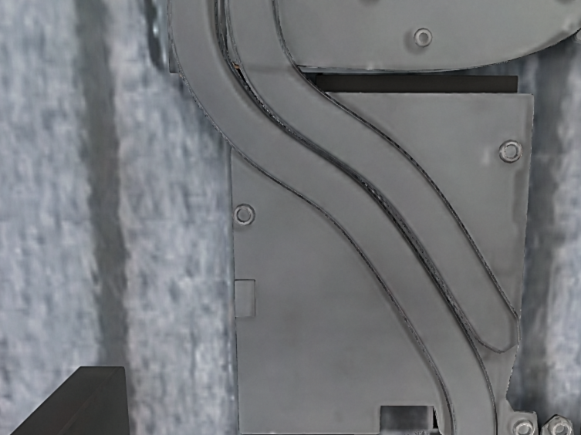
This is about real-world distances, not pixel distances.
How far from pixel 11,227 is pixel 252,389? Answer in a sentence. I get 7.1 cm.
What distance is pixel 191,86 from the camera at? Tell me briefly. 10.7 cm from the camera.
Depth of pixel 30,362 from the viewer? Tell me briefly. Around 13.3 cm.
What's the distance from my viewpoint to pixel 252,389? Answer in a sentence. It's 11.9 cm away.
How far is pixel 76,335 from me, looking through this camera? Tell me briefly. Roughly 13.1 cm from the viewpoint.
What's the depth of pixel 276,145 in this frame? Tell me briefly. Depth: 10.7 cm.
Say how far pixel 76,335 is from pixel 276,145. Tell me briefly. Approximately 7.2 cm.
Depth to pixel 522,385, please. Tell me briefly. 12.5 cm.
